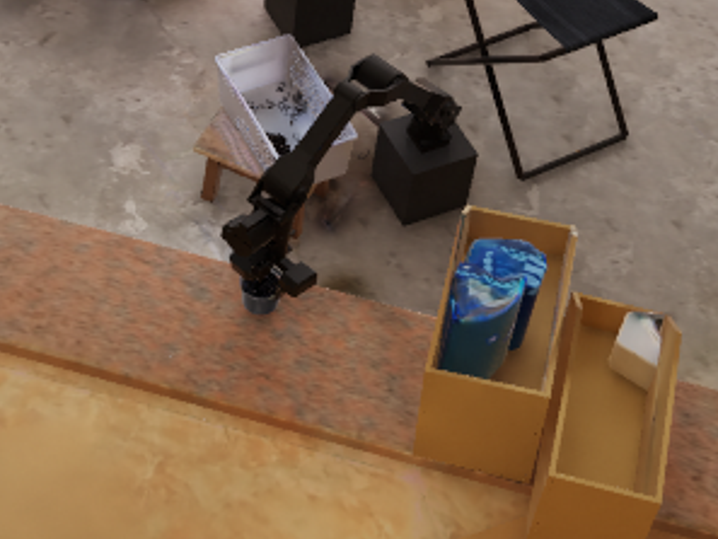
3D distance between the spot at (x=431, y=397) and the spot at (x=245, y=293): 0.4m
distance from camera to the spot at (x=216, y=165): 3.3m
measured depth of the spot at (x=639, y=429): 3.1m
depth at the spot at (x=431, y=397): 2.8m
the spot at (x=620, y=460) z-depth: 3.0m
camera range to the spot at (x=300, y=228): 3.3m
the spot at (x=578, y=424) camera range: 3.0m
true distance the spot at (x=639, y=429) to the spot at (x=300, y=228): 0.7m
